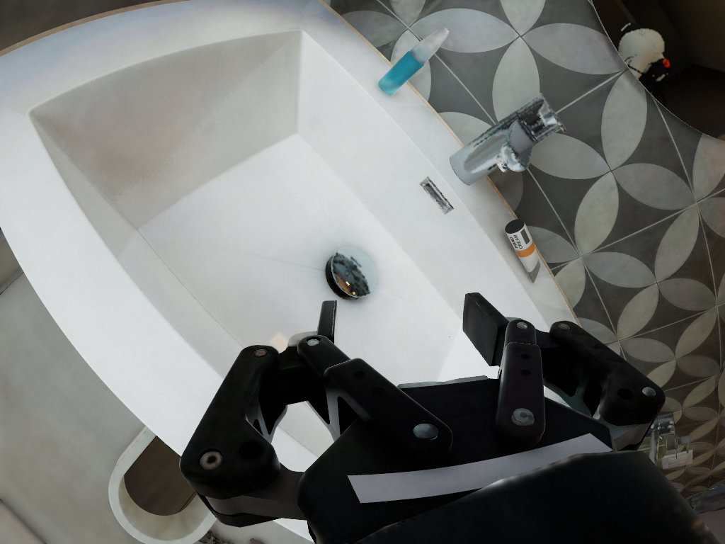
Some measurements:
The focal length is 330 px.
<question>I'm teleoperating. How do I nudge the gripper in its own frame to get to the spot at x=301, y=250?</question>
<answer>0.074 metres left / 0.027 metres down / 0.220 metres forward</answer>
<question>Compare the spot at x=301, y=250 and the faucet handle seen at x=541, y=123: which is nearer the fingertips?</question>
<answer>The spot at x=301, y=250</answer>
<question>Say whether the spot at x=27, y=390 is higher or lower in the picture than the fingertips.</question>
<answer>Lower</answer>
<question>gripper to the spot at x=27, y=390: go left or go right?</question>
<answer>Left</answer>
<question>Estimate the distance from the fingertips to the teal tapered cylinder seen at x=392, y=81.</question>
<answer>0.323 metres</answer>
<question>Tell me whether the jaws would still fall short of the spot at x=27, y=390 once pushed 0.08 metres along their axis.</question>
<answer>No</answer>
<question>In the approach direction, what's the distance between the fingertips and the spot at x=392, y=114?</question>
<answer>0.257 metres</answer>
